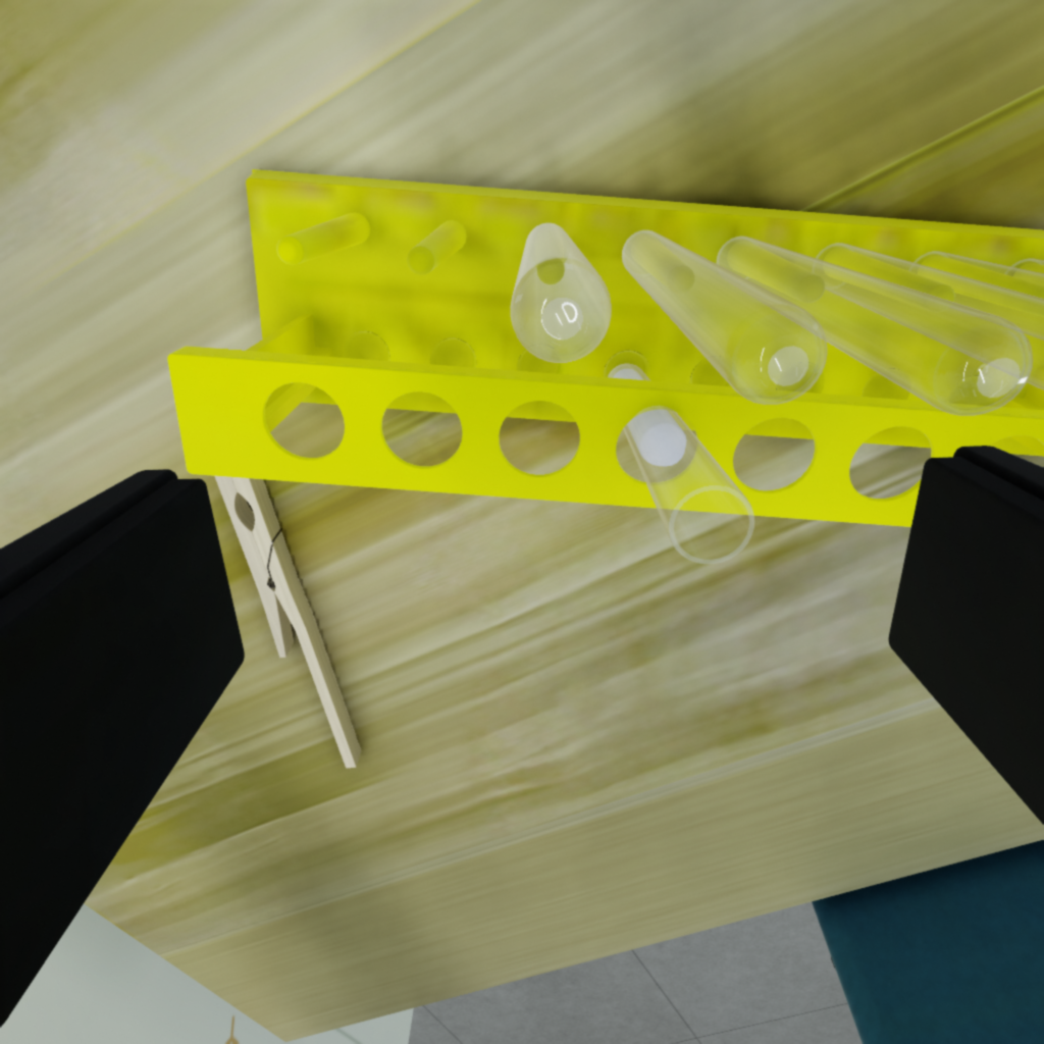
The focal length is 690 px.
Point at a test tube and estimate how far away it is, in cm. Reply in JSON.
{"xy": [658, 448], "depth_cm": 14.7}
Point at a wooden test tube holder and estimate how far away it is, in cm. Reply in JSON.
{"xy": [280, 592], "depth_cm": 30.4}
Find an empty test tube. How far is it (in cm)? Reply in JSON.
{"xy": [969, 357], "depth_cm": 9.8}
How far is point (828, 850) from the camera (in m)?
0.391
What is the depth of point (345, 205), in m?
0.227
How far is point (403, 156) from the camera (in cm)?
23.3
